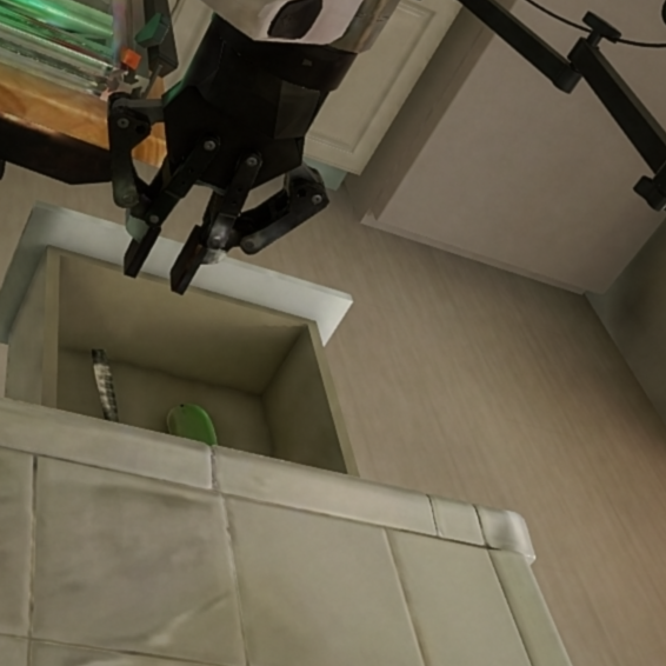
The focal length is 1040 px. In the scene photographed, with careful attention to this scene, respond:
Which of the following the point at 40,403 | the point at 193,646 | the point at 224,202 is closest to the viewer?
the point at 193,646

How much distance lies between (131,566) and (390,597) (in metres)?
0.16

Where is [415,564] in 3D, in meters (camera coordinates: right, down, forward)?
(0.049, 0.140, 0.651)

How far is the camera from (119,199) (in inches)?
22.06

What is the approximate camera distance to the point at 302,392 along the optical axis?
92.6 centimetres

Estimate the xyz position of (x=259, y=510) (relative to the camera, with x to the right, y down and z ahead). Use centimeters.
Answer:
(-4.4, 10.3, 61.7)

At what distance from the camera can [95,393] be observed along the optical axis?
892 mm

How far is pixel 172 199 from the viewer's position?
566 millimetres

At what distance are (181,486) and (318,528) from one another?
8.8cm

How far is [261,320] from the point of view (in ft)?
3.08

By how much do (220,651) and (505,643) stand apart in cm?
19.2

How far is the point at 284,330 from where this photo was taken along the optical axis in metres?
0.95

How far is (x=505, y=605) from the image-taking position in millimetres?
664

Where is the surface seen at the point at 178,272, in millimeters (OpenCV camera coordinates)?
(-92, -36, 610)

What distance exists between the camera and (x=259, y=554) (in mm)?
591

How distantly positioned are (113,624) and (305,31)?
29.8 centimetres

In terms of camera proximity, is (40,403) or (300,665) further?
(40,403)

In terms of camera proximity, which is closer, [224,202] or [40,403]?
[224,202]

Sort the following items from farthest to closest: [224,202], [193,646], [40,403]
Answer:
[40,403] → [224,202] → [193,646]

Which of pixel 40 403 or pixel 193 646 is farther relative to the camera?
pixel 40 403

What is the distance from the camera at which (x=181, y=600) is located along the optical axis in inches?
21.30

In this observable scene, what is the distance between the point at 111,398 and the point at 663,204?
475 millimetres

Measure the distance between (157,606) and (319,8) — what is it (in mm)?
305
